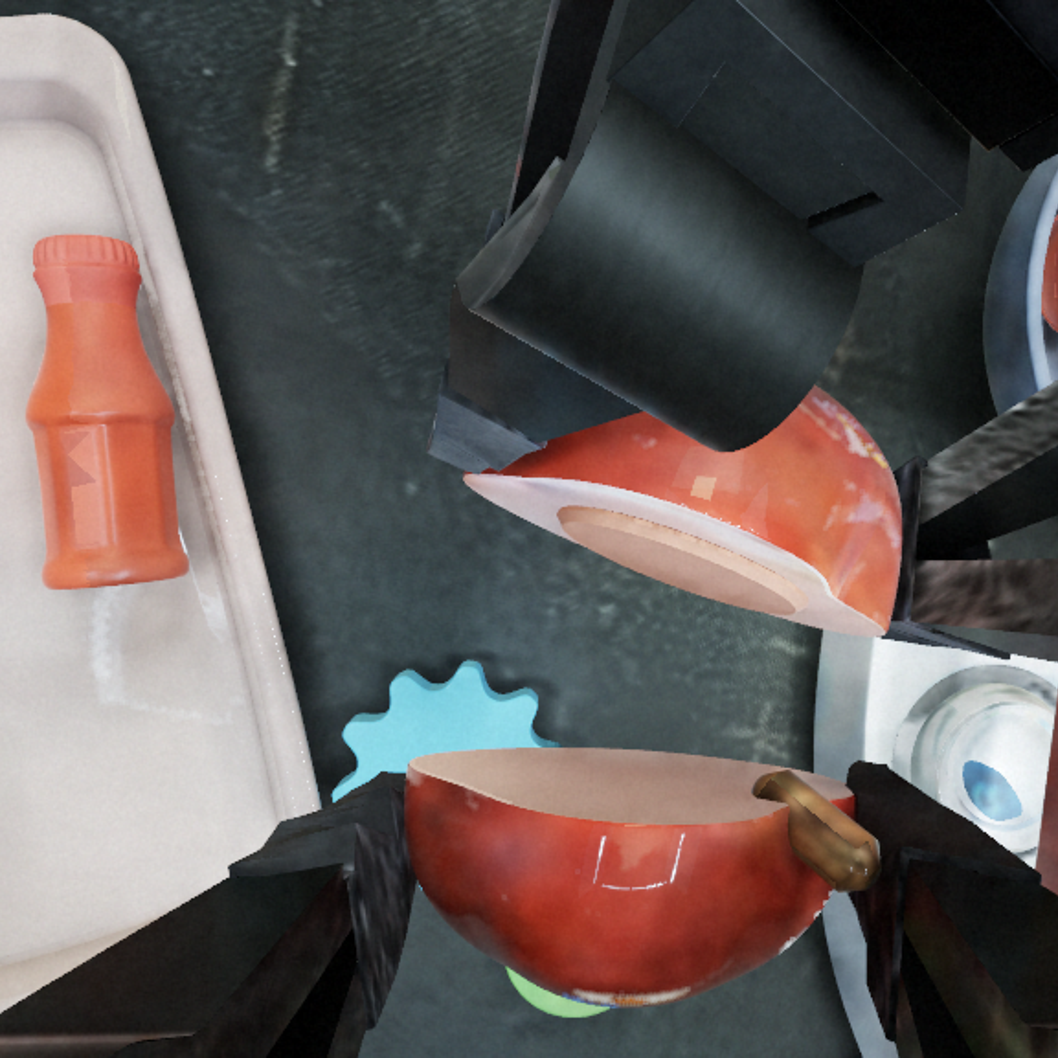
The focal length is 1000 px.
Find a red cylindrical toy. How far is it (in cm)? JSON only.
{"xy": [89, 377], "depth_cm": 20.6}
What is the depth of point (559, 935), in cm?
10.4
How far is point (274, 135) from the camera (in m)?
0.236
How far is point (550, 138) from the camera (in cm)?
9.2
